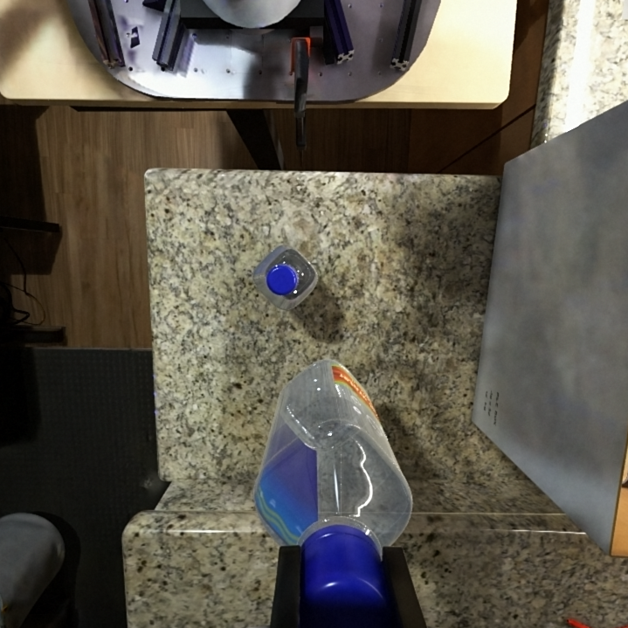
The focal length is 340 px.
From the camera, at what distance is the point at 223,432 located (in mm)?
547

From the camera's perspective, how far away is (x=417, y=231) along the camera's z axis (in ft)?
1.66

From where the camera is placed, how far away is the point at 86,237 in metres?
1.39

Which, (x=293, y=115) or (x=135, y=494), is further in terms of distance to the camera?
(x=135, y=494)

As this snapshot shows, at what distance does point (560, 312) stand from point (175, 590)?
22.75 inches

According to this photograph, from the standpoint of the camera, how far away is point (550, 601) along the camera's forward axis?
466 mm

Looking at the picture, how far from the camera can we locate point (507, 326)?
0.45 metres

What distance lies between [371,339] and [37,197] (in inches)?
60.80

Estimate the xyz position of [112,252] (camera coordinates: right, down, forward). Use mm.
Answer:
(-828, -252, 1399)

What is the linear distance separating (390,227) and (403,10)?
26.3 centimetres

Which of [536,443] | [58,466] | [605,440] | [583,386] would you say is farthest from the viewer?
[58,466]

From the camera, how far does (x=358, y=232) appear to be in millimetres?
504

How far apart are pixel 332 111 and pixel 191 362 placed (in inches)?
47.73

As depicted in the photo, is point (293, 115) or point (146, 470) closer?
point (293, 115)

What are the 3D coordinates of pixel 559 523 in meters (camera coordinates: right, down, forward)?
(0.330, 0.282, 0.465)

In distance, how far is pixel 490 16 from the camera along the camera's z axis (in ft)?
1.46

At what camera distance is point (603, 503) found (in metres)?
0.30
